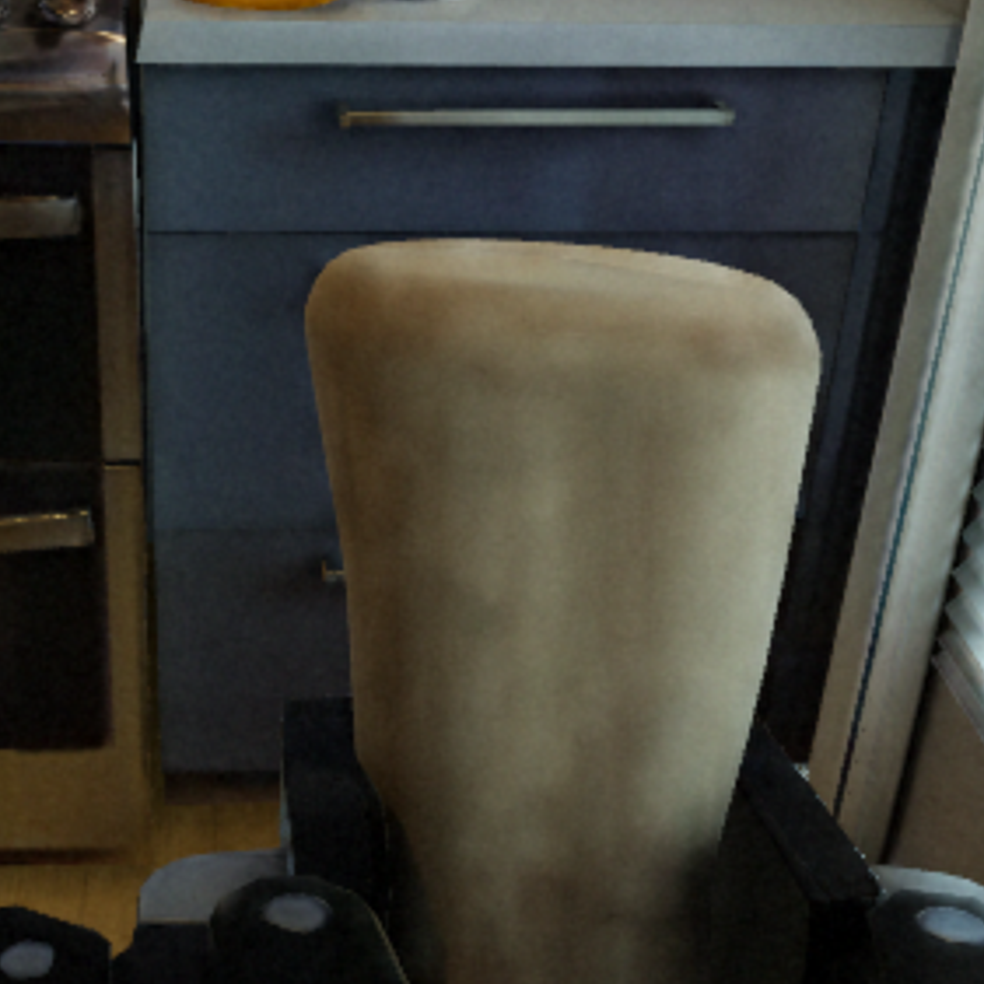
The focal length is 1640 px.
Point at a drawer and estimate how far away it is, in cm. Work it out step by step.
Location: (509, 169)
Edges: (147, 147), (871, 147)
Span in pixels = 871 - 147 = 724 px
Physical span ≈ 63.7 cm
Distance = focal length · physical span / span in pixels = 1640 · 63.7 / 724 = 144.3 cm
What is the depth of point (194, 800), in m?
1.838
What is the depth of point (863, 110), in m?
1.432
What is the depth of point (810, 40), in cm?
138.4
